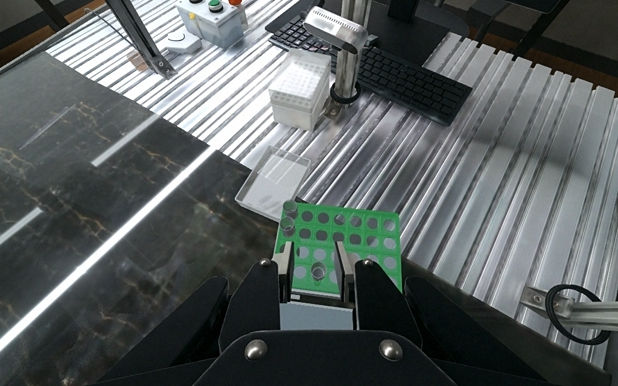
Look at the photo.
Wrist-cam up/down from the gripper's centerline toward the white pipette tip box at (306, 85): up
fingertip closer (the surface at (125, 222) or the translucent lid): the translucent lid
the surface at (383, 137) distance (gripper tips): 14 inches
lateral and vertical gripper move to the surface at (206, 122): left 8 inches / up 4 inches
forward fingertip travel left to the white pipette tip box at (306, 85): 12 inches
